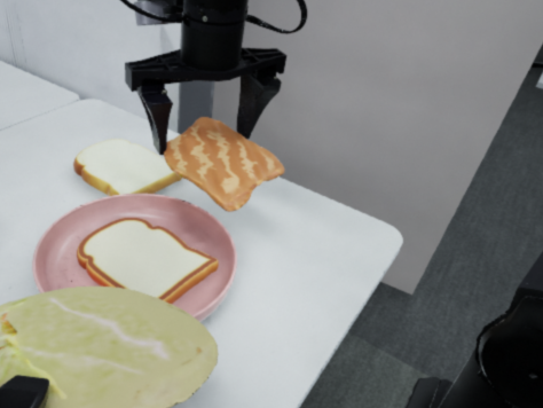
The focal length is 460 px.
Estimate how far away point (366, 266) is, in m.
0.539
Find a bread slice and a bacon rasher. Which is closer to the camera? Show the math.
Bread slice: pixel (164, 252), depth ≈ 50.2 cm
Bacon rasher: pixel (226, 178), depth ≈ 44.4 cm
Compare the depths: 44.4 < 50.2
Closer to the camera: bacon rasher
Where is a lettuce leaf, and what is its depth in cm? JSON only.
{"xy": [160, 355], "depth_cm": 30.6}
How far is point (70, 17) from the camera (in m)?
0.795
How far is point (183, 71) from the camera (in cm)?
41.4
